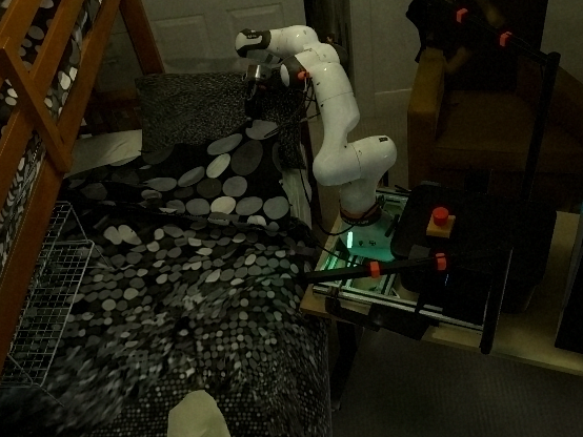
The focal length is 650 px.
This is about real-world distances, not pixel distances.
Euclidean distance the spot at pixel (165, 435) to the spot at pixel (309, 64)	3.9 ft
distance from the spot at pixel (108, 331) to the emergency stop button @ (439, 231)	3.6 ft
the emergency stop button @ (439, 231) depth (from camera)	6.3 ft
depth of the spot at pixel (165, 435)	6.0 ft
